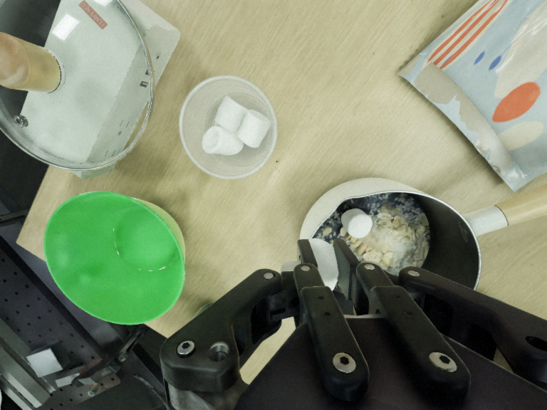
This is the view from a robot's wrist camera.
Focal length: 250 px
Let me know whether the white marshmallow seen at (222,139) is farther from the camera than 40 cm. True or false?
False
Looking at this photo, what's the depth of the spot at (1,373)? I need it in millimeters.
383 mm
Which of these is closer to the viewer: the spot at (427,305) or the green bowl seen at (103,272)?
The spot at (427,305)
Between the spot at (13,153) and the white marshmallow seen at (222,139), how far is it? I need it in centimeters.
140.4 cm
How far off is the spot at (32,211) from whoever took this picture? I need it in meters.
0.339 m
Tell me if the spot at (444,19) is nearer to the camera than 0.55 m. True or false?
True
